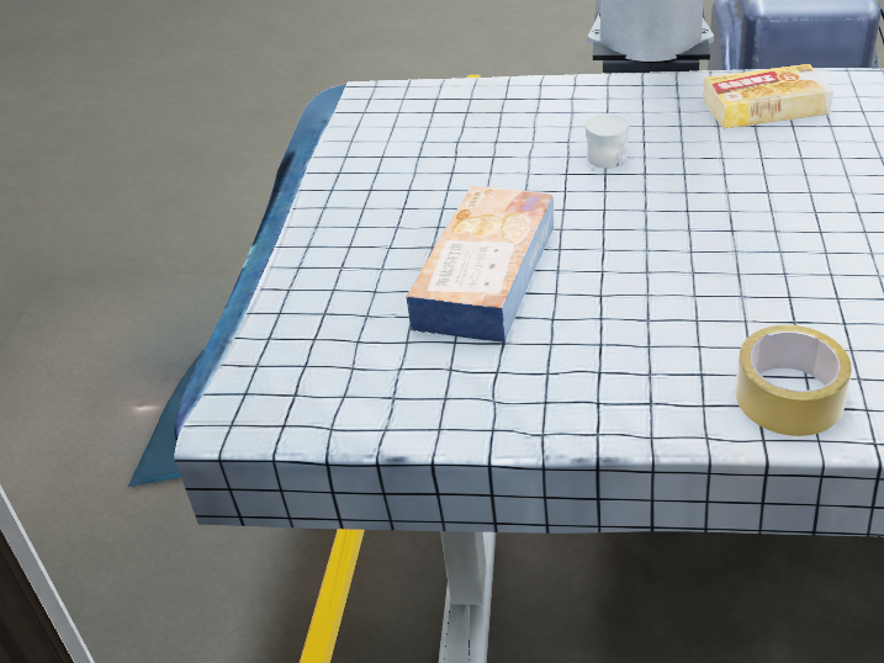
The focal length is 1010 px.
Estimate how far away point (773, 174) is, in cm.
121.4
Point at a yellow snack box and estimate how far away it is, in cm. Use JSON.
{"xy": [732, 110], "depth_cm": 129.0}
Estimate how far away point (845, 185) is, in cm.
118.7
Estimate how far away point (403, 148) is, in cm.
130.7
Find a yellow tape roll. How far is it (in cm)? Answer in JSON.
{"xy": [810, 351], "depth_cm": 92.5}
